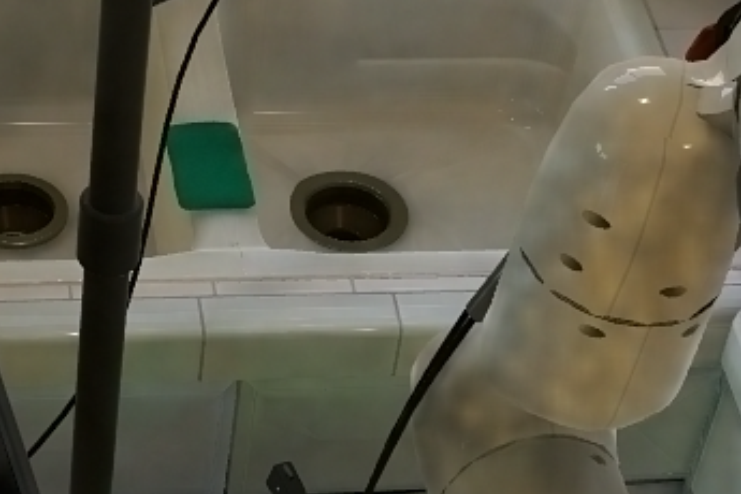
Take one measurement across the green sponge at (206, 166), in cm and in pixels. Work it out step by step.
Real size ≈ 6.3 cm
Opposite edges: (171, 174), (244, 159)
Apparent size = √((244 - 171)² + (174 - 159)²) = 75 px
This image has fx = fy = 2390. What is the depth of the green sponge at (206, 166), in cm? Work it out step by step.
Distance from the camera = focal length × real size / apparent size = 2390 × 6.3 / 75 = 200.8 cm
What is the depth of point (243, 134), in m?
2.316
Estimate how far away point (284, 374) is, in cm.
189.1
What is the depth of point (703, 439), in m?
2.041
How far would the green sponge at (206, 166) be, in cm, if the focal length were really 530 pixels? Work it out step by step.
Distance from the camera = focal length × real size / apparent size = 530 × 6.3 / 75 = 44.5 cm
